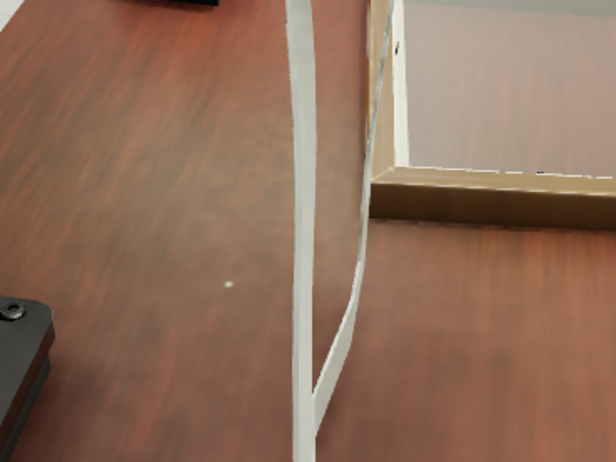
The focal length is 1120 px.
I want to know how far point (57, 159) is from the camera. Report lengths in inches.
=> The depth is 21.9 inches.
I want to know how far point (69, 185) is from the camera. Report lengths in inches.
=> The depth is 21.3 inches.
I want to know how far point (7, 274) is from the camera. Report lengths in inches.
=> The depth is 19.4 inches.
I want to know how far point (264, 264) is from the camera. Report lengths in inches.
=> The depth is 19.8 inches.
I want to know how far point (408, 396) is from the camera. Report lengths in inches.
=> The depth is 17.5 inches.
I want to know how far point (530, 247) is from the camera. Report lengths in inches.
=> The depth is 20.3 inches.
